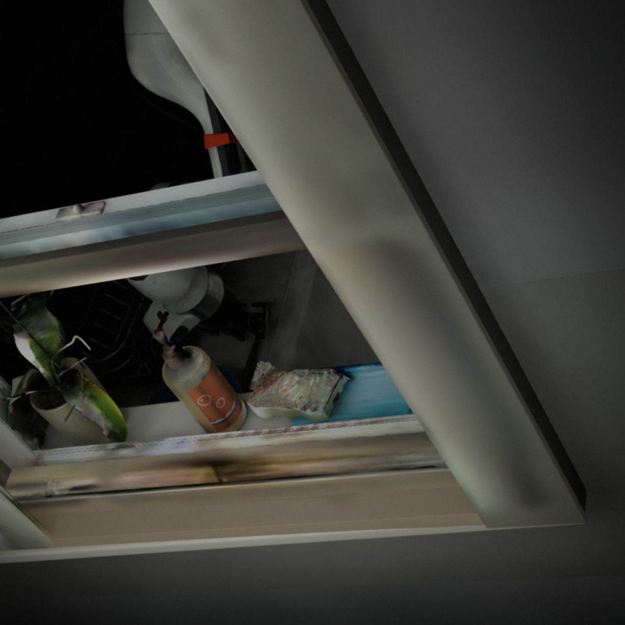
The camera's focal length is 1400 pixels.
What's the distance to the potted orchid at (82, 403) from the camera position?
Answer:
1.8 m.
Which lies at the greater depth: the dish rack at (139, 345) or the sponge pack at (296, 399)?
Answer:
The dish rack.
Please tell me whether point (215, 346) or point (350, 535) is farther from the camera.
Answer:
Point (215, 346).
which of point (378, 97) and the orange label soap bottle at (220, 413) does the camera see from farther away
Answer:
The orange label soap bottle at (220, 413).
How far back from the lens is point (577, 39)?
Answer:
1.0 m.
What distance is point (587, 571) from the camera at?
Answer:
1.6 m.
